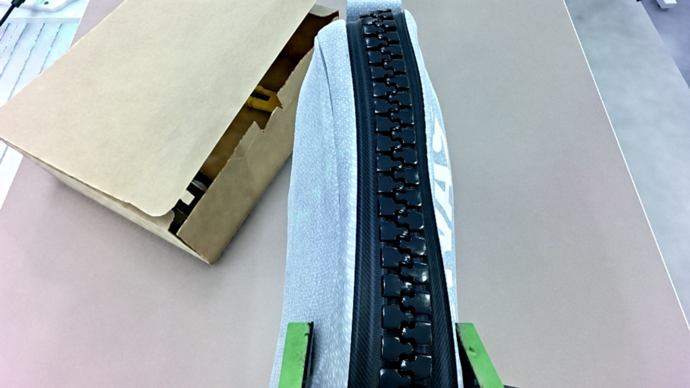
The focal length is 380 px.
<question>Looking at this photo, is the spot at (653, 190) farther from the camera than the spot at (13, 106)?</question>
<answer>Yes</answer>
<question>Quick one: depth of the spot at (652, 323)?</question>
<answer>Approx. 30.6 cm</answer>
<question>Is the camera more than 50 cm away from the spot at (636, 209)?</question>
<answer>No</answer>
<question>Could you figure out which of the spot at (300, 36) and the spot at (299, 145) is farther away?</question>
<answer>The spot at (300, 36)</answer>
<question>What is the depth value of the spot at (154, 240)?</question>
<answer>Approx. 34.0 cm</answer>
